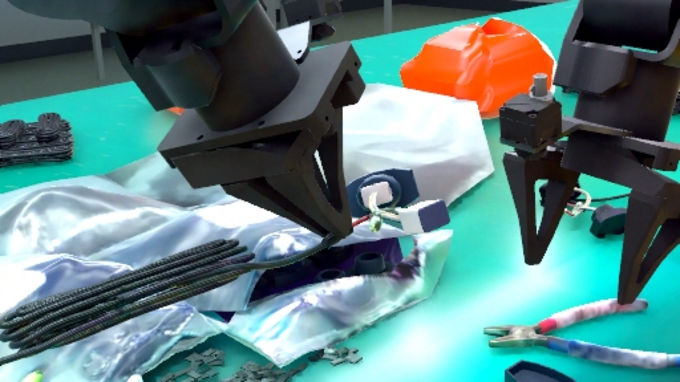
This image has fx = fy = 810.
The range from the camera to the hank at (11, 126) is 1194 millimeters.
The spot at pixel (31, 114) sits 1417 millimeters from the camera.
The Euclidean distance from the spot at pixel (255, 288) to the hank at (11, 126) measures 647 millimeters.
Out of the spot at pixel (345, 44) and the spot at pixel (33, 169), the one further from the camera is the spot at pixel (33, 169).
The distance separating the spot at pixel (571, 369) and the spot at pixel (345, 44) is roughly 333 millimeters.
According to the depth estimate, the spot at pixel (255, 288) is 726 millimeters from the camera.
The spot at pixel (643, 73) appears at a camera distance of 475 millimeters.
